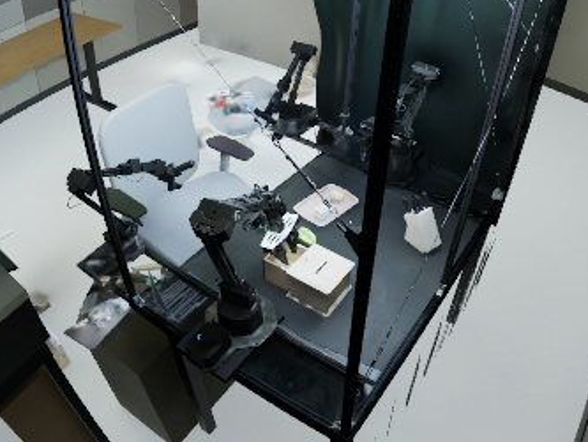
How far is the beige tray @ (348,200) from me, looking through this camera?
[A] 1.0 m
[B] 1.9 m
B

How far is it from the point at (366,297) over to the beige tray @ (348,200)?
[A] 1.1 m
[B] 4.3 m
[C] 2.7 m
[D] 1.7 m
A

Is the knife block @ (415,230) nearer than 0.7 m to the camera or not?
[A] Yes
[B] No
B

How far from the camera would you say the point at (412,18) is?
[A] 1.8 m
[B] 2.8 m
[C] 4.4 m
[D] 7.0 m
A

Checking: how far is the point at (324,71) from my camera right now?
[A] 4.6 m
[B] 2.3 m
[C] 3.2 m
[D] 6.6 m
B

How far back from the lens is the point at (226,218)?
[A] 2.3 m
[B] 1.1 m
B

